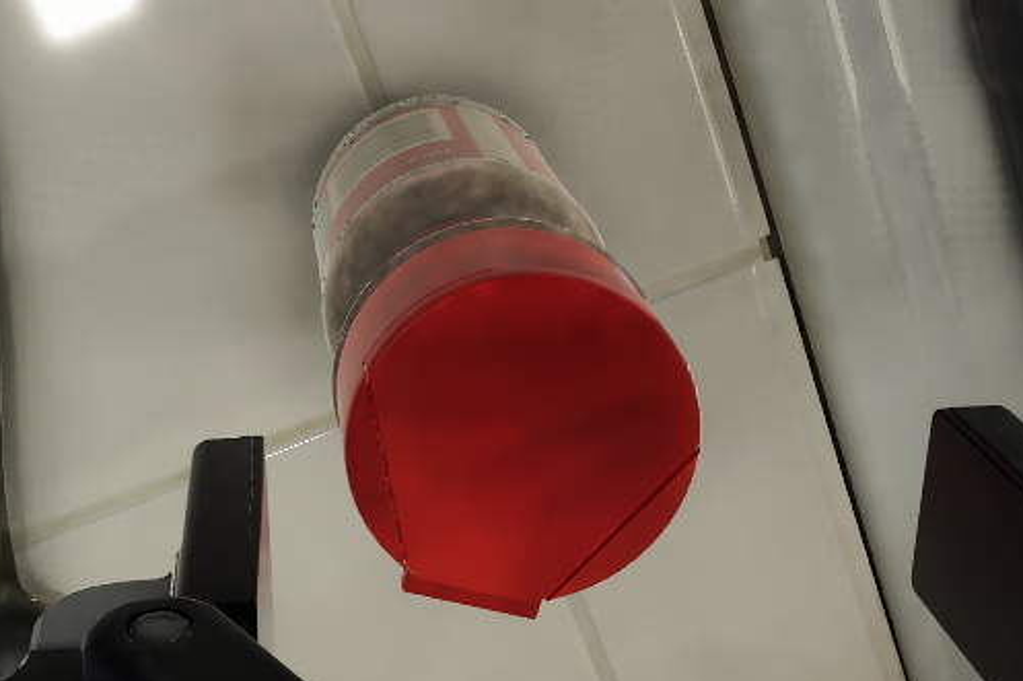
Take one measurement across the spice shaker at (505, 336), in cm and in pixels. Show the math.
Actual size ≈ 4.3 cm
Edges: (339, 432), (625, 268)
Apparent size = sqrt((625 - 339)^2 + (432 - 268)^2) = 330 px
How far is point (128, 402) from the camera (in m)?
0.315
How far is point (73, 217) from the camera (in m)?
0.300
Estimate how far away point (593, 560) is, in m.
0.200
